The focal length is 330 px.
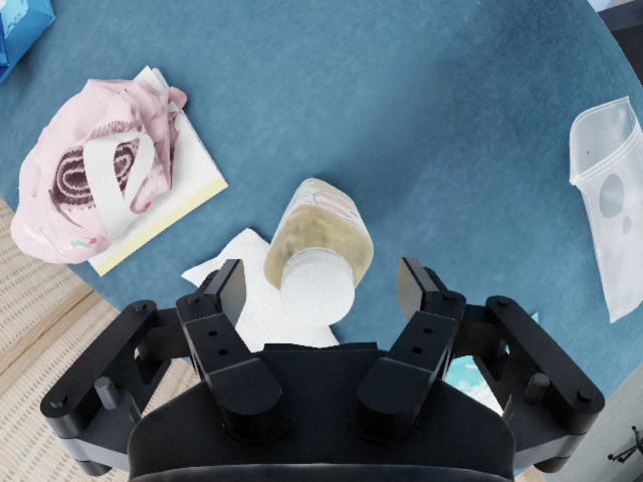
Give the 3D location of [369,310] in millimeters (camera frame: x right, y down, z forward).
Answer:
(53, 77, 358)

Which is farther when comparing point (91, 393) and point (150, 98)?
point (150, 98)

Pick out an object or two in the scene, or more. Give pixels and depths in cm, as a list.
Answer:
- pink fabric [62, 208]: 21.6 cm

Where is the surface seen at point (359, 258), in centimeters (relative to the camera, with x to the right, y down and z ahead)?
(2.1, 1.0, 18.6)

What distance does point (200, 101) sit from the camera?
290 millimetres

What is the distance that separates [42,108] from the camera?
11.05 inches

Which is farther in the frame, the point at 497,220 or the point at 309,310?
the point at 497,220

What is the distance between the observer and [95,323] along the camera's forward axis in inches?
25.17

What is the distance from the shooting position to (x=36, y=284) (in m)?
0.562

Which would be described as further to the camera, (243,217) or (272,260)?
(243,217)

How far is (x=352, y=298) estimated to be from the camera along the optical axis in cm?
15.8

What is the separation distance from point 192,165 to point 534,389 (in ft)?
1.042

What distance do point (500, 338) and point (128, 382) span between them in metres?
0.119

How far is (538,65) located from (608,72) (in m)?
0.127

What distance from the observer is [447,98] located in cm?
28.9

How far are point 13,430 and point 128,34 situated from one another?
627 millimetres

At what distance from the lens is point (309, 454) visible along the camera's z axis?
0.172 feet

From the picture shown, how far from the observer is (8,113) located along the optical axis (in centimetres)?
27.8
